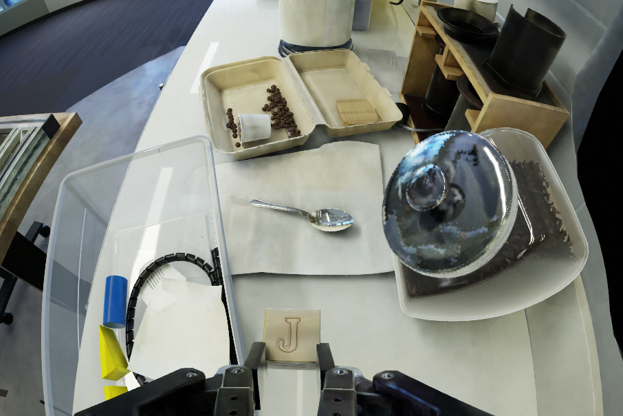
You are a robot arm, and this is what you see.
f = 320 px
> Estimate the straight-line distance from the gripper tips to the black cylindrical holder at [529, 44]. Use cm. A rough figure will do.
I'd put it at 35 centimetres.
